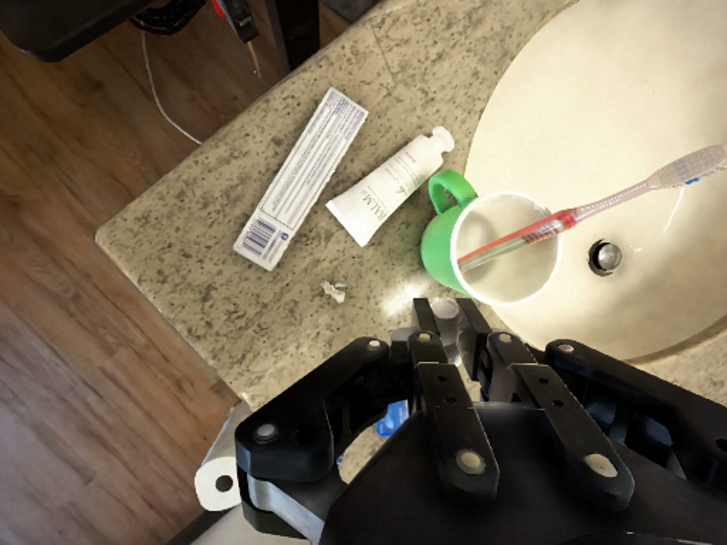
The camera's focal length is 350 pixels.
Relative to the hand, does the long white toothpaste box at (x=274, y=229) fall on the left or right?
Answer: Left
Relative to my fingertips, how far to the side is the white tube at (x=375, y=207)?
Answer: 3.2 cm left
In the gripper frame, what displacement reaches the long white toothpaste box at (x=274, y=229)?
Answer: 10.8 cm left; 2.2 cm up; 10.3 cm forward
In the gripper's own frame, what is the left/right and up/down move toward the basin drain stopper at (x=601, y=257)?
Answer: 27.9 cm right; 5.9 cm down
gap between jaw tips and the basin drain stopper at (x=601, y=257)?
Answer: 42.6 cm
